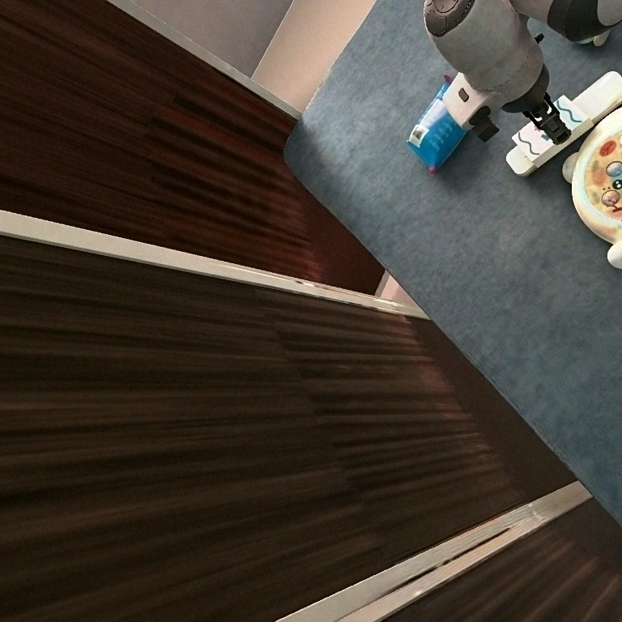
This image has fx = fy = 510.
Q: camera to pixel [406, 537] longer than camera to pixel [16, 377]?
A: Yes.
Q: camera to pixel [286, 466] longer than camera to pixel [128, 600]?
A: Yes.
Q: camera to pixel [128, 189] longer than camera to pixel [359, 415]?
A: Yes.
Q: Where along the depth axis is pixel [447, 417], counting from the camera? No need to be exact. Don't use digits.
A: One hundred one centimetres.
